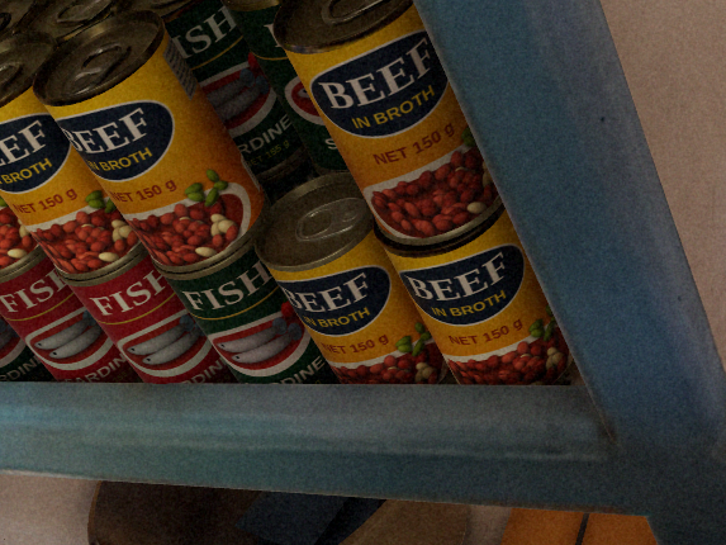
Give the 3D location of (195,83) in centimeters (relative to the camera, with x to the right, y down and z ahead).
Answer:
(-6.2, -7.0, 45.6)

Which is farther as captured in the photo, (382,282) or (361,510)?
(361,510)

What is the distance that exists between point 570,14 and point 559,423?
17.7cm

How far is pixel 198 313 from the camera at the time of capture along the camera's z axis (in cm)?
49.6

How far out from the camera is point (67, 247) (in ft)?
1.617

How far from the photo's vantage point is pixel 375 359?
48.2cm

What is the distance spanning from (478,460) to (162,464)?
0.532 feet

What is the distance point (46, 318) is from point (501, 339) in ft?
0.708

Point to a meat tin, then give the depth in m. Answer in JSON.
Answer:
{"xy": [183, 204], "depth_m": 0.458}

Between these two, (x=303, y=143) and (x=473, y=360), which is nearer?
(x=473, y=360)

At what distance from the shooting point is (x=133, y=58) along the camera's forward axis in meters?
0.437

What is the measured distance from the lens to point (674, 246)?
36.7 cm

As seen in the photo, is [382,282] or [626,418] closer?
[626,418]

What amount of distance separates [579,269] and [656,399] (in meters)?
0.060

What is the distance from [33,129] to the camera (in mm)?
460

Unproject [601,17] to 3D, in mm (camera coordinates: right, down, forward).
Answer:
(62, -66, 318)

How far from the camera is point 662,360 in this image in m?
0.378

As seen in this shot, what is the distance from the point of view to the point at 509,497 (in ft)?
1.534
